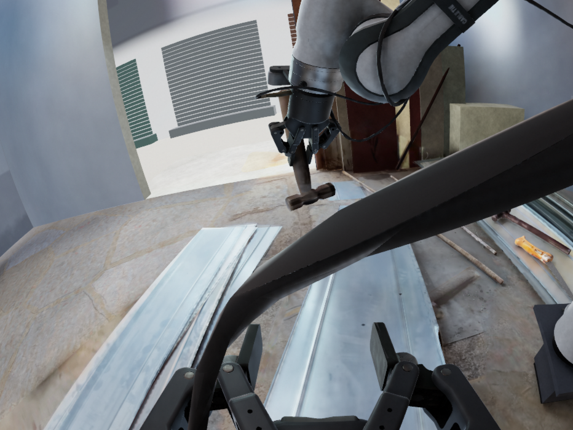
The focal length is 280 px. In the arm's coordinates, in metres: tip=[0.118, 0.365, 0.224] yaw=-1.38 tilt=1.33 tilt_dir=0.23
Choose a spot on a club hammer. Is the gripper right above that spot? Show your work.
Club hammer: pixel (307, 200)
Going straight down, the gripper lands at: (337, 428)
Offset right in the picture: about -0.024 m
Offset up in the picture: about 0.391 m
Picture right, in the arm's axes = (cos(yaw), sin(yaw)) = (cos(-1.38), sin(-1.38)) = (0.190, -0.982)
Picture up, in the arm's axes = (-sin(yaw), cos(yaw)) = (0.982, 0.190)
Move = offset right * picture right + offset up * picture up = -0.024 * (0.190, -0.982) + 0.391 * (0.982, 0.190) = (0.379, 0.098) m
Target = tip + move = (0.118, 0.365) + (0.379, 0.098) = (0.497, 0.463) m
Distance to move = sqrt(0.379^2 + 0.098^2) = 0.391 m
Lined up (within 0.02 m)? 0.391 >= 0.02, so no
